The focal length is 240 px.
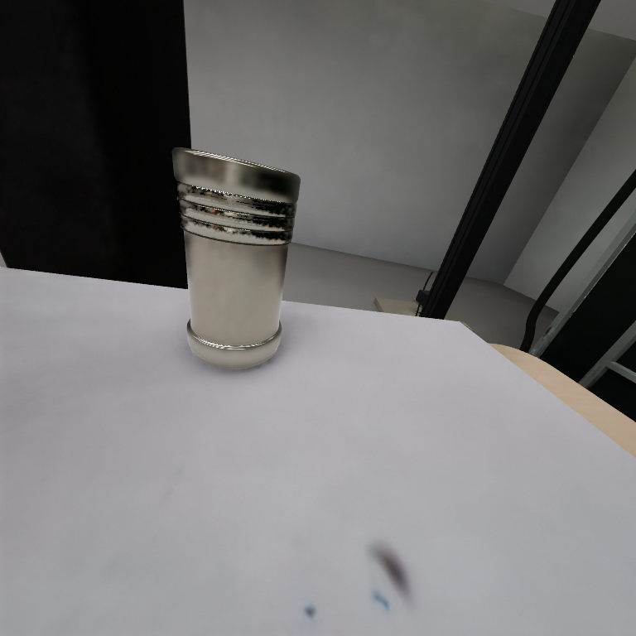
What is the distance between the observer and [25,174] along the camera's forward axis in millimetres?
199

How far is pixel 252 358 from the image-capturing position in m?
0.101

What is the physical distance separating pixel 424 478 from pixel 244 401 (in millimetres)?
67

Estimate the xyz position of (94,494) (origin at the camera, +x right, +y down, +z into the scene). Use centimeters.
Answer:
(-5.5, 4.3, 5.8)

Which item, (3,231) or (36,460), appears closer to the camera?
(36,460)

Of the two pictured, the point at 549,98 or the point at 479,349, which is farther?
the point at 549,98

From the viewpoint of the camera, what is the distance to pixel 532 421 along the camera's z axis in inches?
4.32

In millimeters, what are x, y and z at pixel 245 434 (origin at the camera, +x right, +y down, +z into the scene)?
(-24, 39, 78)

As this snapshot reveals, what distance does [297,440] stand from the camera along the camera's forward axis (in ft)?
0.261

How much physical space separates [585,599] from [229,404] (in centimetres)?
10.9

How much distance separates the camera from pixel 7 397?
74 millimetres

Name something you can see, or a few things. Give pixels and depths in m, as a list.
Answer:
- silver metal shaker canister (247,290): 0.087 m

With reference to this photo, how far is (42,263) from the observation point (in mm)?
236

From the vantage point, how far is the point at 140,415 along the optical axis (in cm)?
7.7

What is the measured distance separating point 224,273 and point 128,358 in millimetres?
59

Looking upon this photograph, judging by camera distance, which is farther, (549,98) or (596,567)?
(549,98)

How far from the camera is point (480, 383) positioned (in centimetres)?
12.8

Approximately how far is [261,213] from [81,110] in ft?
0.735
